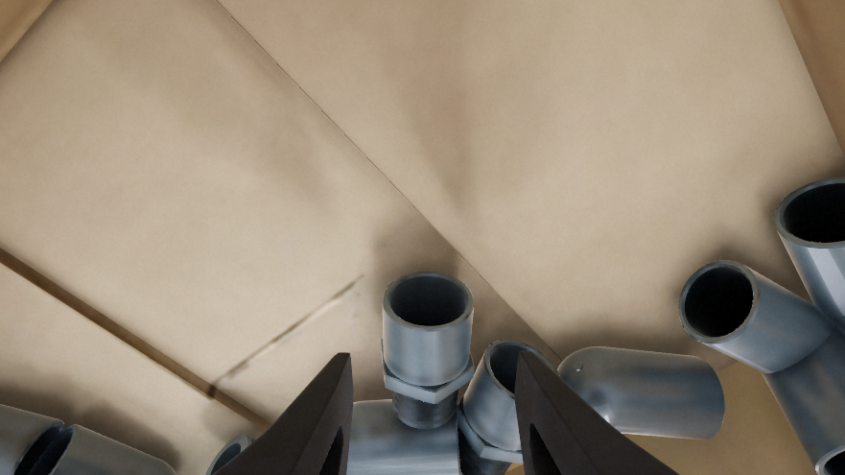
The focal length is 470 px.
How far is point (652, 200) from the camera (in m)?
0.134
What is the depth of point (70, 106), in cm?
11.9
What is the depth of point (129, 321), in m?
0.152
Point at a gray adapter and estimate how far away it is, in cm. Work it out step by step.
Pixel: (444, 312)
Edge pixels: (426, 271), (428, 428)
Span in pixels = √((428 − 426)² + (428 − 271)²) = 157 px
True span ≈ 4.7 cm
Distance = focal length × true span ÷ span in pixels = 470 × 4.7 ÷ 157 = 14.1 cm
